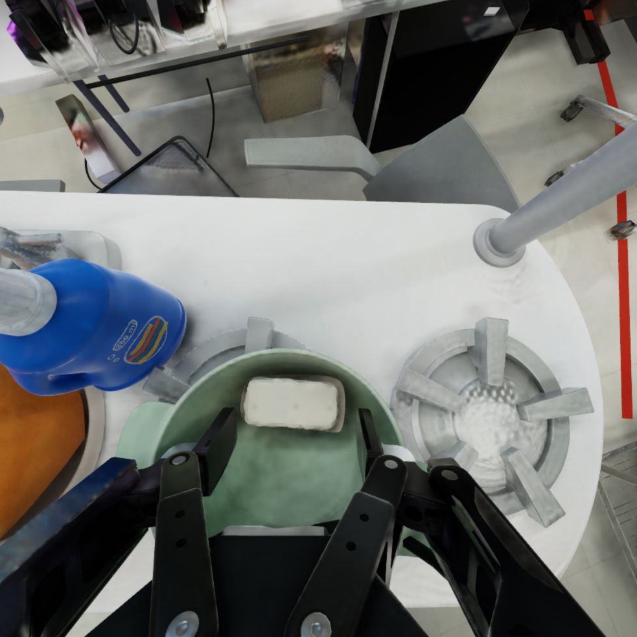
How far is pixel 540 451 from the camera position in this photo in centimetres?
20.6

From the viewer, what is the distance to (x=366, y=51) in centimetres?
95.5

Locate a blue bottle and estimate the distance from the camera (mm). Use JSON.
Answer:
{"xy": [85, 347], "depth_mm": 131}

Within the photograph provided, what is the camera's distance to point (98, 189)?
1.152m

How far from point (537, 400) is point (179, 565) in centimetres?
22.9

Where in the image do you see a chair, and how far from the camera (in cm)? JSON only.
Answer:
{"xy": [448, 165], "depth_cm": 39.9}

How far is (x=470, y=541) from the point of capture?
8.0 cm

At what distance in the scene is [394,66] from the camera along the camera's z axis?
32.97 inches

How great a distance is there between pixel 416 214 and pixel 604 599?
1.661 m

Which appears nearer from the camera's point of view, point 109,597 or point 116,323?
point 116,323

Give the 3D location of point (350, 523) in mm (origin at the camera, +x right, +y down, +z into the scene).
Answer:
(9, 54, 75)

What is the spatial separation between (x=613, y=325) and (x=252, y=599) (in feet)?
5.468

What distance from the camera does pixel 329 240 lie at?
23.4cm

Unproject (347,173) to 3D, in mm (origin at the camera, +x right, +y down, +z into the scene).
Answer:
(125, -622, 1205)

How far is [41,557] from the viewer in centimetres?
7.2

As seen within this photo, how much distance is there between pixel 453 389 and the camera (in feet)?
0.679

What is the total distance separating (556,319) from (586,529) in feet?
4.583

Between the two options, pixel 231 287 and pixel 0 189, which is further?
pixel 0 189

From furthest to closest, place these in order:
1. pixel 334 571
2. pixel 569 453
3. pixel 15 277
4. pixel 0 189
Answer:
pixel 0 189, pixel 569 453, pixel 15 277, pixel 334 571
